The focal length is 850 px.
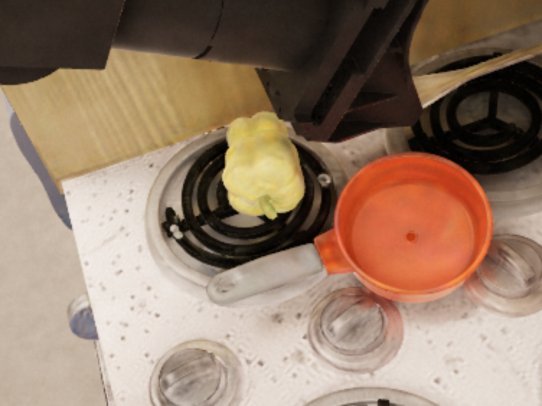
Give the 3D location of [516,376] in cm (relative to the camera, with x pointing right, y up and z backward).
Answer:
(13.2, -9.4, -45.7)

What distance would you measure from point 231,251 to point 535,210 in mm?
185

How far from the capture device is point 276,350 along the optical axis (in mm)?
482

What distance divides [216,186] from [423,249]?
13.4 cm

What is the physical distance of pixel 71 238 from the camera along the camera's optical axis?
1298mm

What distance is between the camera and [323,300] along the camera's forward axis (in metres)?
0.492

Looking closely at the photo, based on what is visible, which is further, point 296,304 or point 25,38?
point 296,304

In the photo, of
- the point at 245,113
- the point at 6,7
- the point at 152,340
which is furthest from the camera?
the point at 245,113

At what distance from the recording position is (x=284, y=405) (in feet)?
1.516

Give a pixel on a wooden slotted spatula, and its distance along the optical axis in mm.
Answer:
[449, 82], 511 mm

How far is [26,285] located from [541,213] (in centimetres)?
91.8

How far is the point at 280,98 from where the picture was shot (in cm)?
45.1

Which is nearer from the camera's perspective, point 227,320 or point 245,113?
point 227,320

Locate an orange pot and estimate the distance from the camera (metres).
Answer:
[431, 220], 0.505 metres

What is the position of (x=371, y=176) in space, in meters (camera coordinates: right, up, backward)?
(0.060, 0.016, -0.505)

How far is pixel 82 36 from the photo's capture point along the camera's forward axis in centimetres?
33.5

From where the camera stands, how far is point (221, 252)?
1.663 ft

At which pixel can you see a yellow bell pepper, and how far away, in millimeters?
(258, 150), 484 millimeters

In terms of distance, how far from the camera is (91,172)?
57.5 cm

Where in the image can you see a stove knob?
(178,380)

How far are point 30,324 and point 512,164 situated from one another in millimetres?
880
